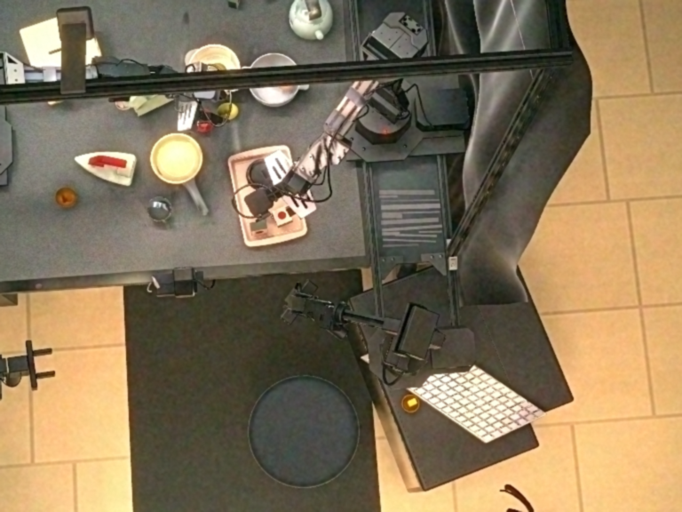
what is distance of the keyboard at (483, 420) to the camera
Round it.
Roughly 3.0 m
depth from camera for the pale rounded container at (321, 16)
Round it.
Roughly 2.8 m
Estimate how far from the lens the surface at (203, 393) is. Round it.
Roughly 3.5 m
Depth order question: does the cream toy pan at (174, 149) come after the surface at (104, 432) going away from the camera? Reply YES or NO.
NO
